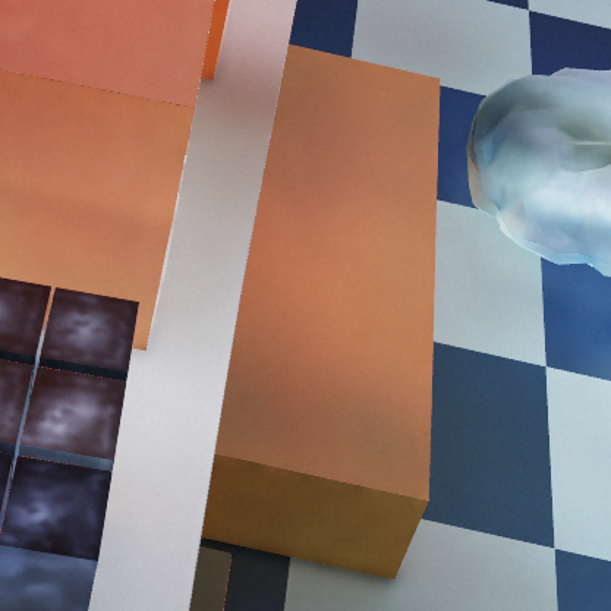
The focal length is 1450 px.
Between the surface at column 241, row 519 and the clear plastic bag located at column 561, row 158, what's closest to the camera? the surface at column 241, row 519
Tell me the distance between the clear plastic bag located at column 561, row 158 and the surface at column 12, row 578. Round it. 6 feet
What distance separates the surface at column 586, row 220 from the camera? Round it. 7 feet
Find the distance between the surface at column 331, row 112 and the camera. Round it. 7 feet
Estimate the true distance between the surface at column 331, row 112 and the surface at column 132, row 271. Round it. 4 feet
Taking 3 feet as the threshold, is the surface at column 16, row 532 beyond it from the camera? no
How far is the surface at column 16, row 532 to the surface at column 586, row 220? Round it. 5 feet
